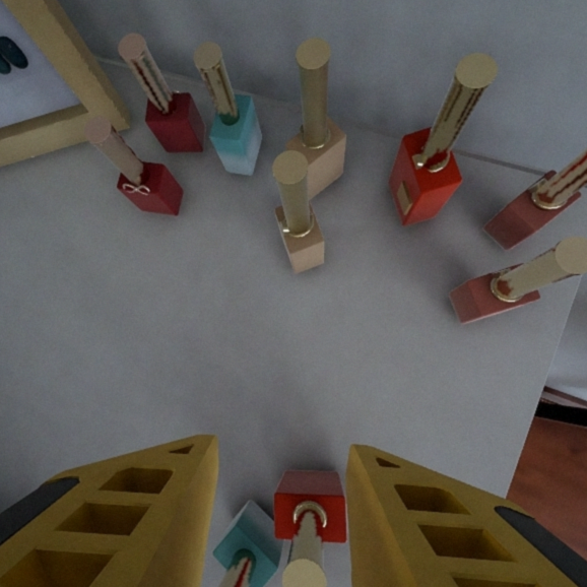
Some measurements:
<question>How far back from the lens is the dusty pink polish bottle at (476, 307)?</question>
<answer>18.3 centimetres</answer>
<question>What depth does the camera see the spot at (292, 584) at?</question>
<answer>10.3 centimetres</answer>
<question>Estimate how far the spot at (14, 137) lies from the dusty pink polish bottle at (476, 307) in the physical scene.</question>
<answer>34.1 centimetres</answer>
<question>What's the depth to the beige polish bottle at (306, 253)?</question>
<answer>20.2 centimetres</answer>
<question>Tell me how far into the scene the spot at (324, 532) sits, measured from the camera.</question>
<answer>15.2 centimetres</answer>
